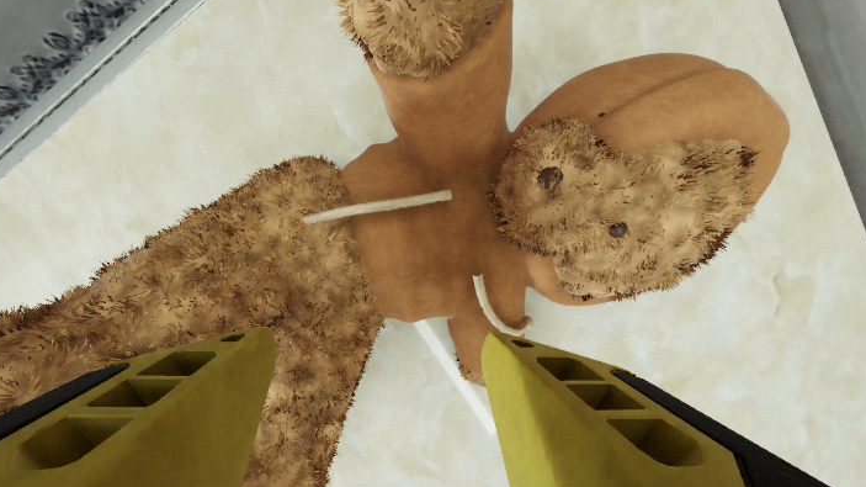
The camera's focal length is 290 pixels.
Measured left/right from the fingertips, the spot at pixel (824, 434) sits thirty-three centimetres to the right.
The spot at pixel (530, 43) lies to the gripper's right.
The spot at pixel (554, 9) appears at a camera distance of seventeen centimetres.
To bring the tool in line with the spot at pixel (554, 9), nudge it right.
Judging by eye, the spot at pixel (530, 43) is seventeen centimetres from the camera.
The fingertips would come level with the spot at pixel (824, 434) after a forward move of four centimetres.
